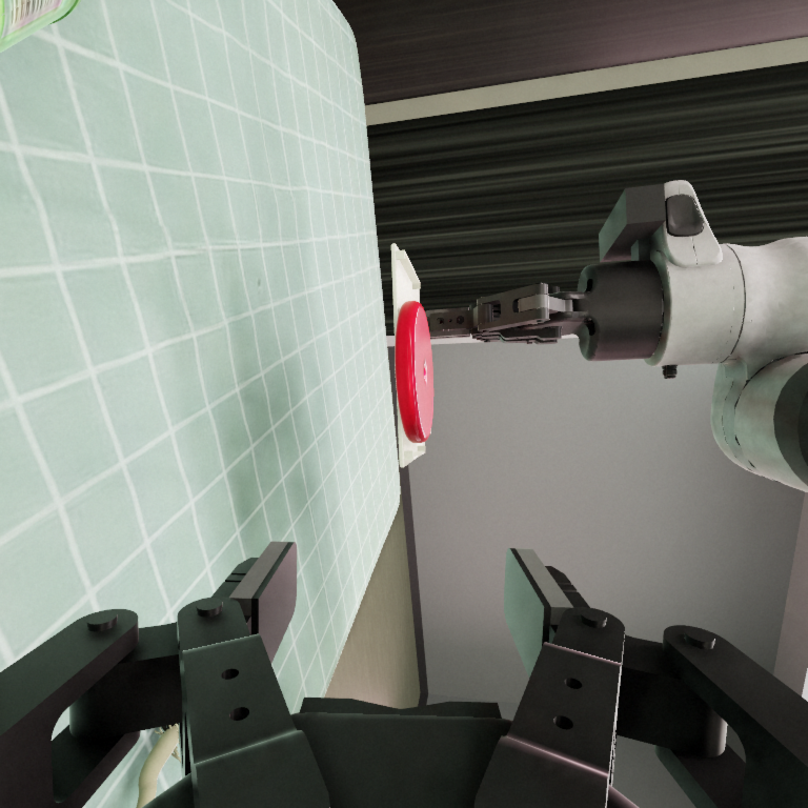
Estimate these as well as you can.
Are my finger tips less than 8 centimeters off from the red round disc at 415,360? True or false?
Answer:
false
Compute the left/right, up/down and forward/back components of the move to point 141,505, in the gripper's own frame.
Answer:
left: 13.7 centimeters, down: 1.3 centimeters and forward: 11.3 centimeters
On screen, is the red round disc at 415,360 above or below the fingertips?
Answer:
above
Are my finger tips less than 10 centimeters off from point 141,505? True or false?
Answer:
false
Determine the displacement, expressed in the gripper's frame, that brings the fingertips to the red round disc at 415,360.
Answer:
right: 0.8 centimeters, up: 6.3 centimeters and forward: 16.0 centimeters
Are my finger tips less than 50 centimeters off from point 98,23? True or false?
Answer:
true
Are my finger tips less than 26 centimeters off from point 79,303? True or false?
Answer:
true
